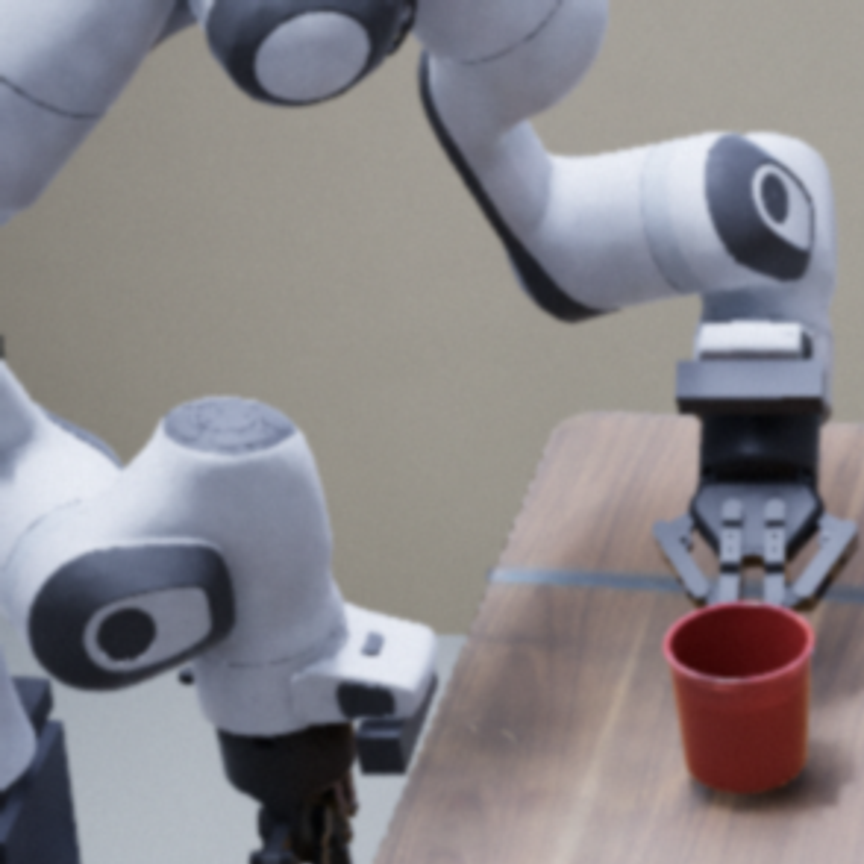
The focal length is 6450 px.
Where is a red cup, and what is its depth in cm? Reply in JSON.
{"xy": [768, 680], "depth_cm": 385.8}
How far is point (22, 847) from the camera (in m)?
3.950
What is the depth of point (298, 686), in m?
3.488
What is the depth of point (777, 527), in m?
3.978
